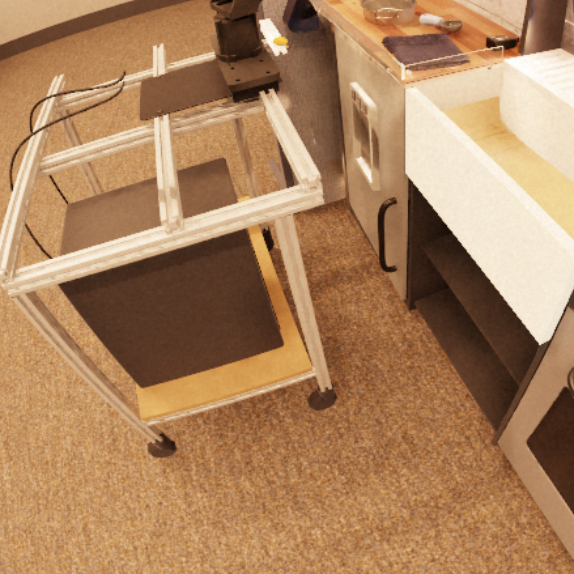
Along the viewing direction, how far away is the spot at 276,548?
About 701 mm from the camera.

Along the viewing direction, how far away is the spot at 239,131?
About 846 mm from the camera.

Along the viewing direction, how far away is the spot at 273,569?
About 680 mm from the camera.

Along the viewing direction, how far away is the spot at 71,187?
About 1398 mm from the camera.

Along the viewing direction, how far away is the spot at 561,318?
About 419 mm from the camera.

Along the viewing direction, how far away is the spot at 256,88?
About 561 mm from the camera.

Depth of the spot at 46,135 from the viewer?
About 613 mm.

